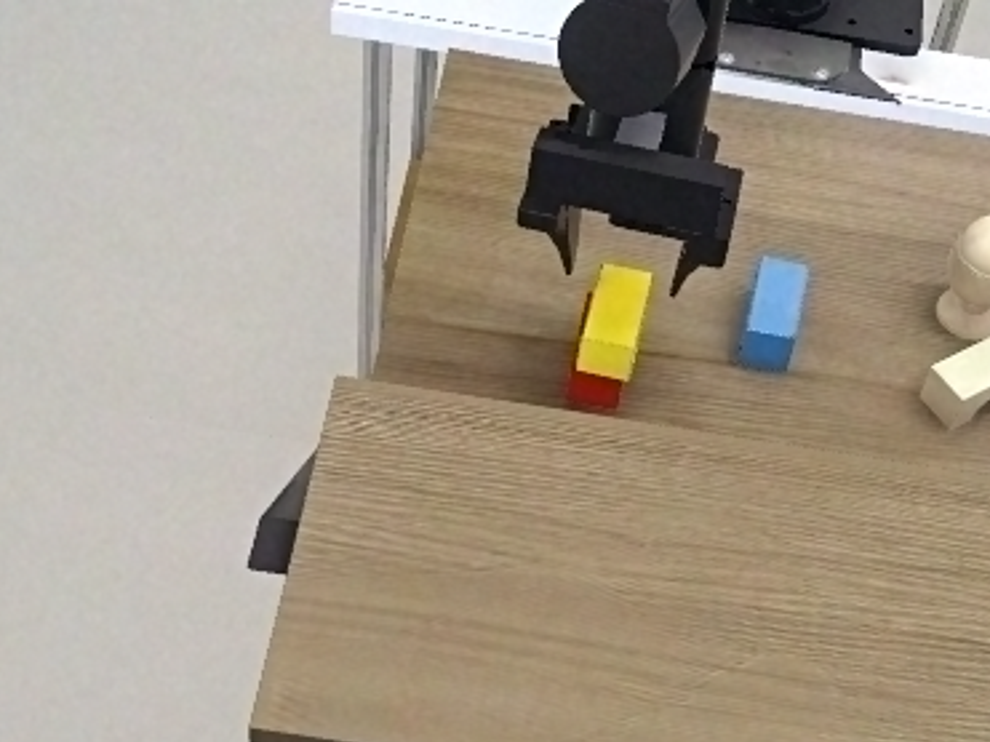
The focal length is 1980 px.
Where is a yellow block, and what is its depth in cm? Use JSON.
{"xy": [623, 292], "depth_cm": 111.4}
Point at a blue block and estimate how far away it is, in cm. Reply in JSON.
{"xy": [764, 348], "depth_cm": 115.6}
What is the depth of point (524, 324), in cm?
117.0
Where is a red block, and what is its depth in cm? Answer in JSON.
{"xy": [604, 391], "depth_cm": 112.7}
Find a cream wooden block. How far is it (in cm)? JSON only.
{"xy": [953, 388], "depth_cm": 113.9}
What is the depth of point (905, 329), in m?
1.202
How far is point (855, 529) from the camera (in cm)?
93.9
